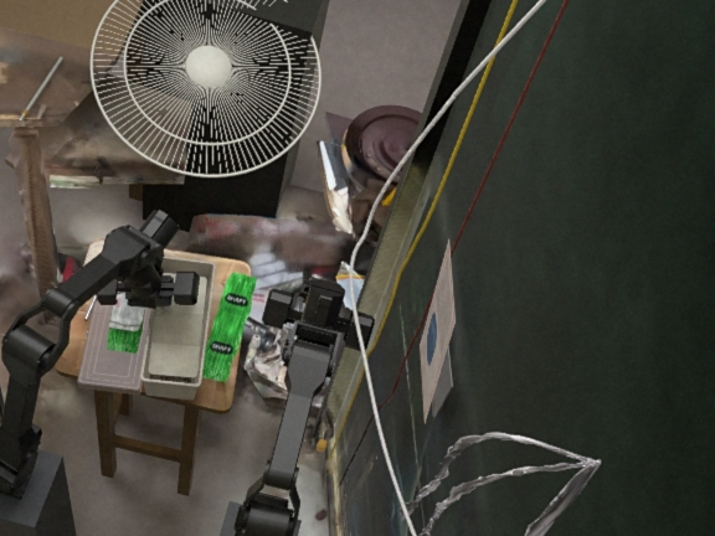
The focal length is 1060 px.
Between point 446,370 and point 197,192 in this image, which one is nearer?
point 446,370

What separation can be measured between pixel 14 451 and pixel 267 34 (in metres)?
1.07

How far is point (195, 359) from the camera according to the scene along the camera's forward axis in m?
2.03

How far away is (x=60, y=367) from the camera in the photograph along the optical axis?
6.738 feet

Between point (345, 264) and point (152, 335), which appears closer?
point (152, 335)

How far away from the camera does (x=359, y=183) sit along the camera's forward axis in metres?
2.15

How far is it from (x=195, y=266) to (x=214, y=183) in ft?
2.53

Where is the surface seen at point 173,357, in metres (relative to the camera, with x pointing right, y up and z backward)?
(-0.353, -0.172, -2.028)

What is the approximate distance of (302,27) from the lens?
7.608 ft

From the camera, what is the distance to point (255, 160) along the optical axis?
2745 mm

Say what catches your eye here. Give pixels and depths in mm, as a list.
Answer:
- crumpled white packaging (338, 199): 2157 mm

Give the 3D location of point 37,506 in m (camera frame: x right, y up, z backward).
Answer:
(-0.577, -0.431, -1.913)

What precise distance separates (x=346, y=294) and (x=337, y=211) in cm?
65.9

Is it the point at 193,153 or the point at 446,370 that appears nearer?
the point at 446,370

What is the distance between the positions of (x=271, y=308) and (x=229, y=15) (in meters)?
0.84

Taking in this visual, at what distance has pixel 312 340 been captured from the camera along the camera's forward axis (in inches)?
66.46

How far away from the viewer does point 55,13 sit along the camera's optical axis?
7.627 ft

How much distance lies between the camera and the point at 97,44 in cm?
230.1
